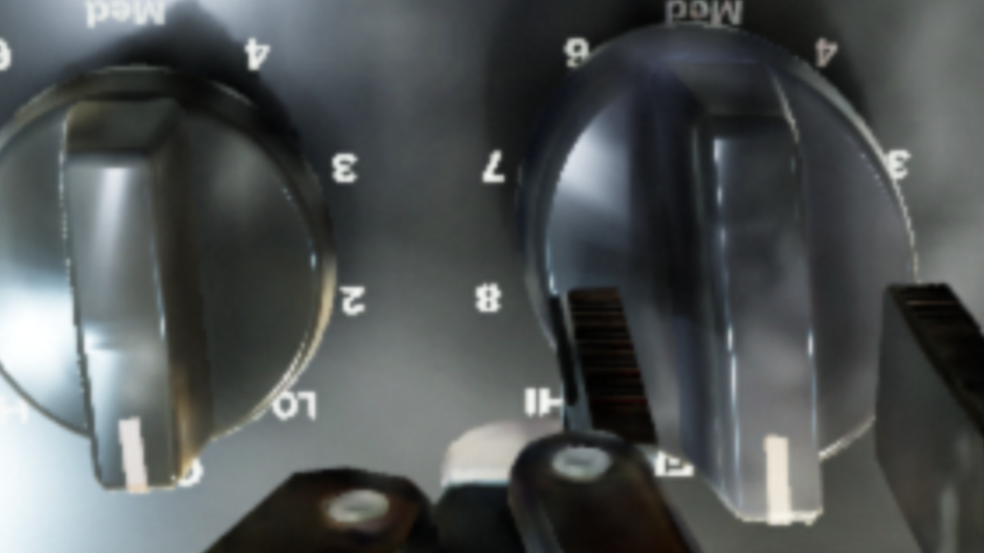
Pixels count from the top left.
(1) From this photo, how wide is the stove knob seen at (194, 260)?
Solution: 4.7 centimetres
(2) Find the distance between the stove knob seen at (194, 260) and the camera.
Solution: 18.4 centimetres
